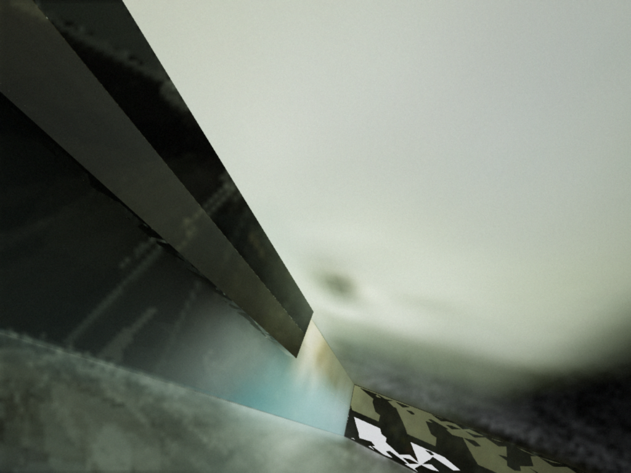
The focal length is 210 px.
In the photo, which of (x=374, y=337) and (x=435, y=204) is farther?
(x=374, y=337)

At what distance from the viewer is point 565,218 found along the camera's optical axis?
0.532 ft

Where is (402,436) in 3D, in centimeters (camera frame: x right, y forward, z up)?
(37.4, 88.9, -85.9)

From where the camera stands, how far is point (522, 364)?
1.130ft

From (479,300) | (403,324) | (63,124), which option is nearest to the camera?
(63,124)

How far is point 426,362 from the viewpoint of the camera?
491 mm

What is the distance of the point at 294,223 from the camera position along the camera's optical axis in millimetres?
283

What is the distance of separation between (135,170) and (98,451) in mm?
180

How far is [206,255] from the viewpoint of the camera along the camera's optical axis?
232 millimetres

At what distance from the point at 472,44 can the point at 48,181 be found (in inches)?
11.15

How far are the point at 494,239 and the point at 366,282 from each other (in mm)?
174

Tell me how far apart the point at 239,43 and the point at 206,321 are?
0.286 metres

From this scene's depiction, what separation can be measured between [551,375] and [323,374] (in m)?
0.527

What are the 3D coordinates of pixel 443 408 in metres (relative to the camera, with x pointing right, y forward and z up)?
(0.473, 0.766, -0.635)

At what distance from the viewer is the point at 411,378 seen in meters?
0.629

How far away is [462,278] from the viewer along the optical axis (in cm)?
24.9

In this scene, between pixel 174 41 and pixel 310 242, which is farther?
pixel 310 242

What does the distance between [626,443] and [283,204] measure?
84.9 cm

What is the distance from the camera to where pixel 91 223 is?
0.541 ft

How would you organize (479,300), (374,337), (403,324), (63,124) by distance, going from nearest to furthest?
(63,124)
(479,300)
(403,324)
(374,337)

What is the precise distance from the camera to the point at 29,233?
0.139m

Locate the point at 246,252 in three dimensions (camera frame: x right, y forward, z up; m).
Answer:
(-0.095, 0.288, -0.022)

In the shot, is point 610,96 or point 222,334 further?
point 222,334
